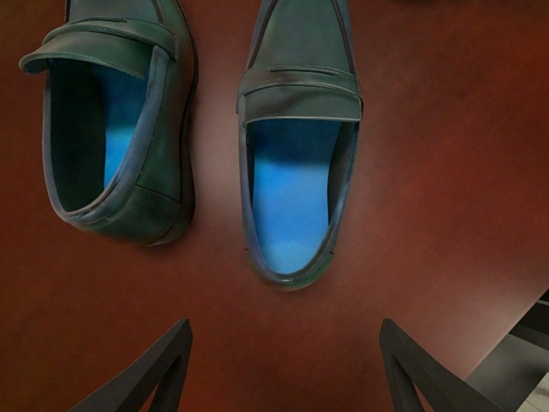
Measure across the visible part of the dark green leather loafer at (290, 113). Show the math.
Physical span ≈ 8.8 cm
Edges: (236, 113), (362, 113)
Apparent span = 362 − 236 = 126 px
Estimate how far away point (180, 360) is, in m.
0.116
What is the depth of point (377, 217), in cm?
26.4
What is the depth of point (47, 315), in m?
0.269
